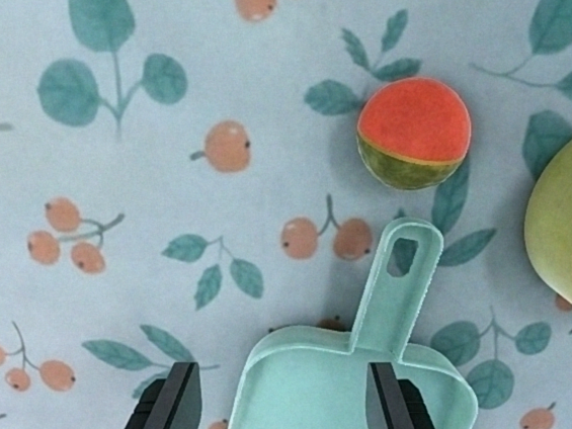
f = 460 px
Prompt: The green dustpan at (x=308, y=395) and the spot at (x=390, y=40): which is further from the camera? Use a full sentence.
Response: Between the green dustpan at (x=308, y=395) and the spot at (x=390, y=40), the greater distance from the camera belongs to the green dustpan at (x=308, y=395).

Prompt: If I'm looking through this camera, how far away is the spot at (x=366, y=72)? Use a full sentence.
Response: Along the camera's viewing axis, the spot at (x=366, y=72) is 0.222 meters out.

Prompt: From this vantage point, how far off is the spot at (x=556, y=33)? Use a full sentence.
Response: From where the picture was taken, the spot at (x=556, y=33) is about 0.215 meters away.

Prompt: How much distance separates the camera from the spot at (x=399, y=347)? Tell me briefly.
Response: The spot at (x=399, y=347) is at a depth of 0.228 meters.

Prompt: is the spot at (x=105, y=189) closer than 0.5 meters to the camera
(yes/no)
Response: Yes.

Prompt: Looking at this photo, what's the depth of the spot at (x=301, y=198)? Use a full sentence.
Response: From the viewpoint of this photo, the spot at (x=301, y=198) is 0.240 meters away.

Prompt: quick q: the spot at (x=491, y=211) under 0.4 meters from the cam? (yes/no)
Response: Yes.

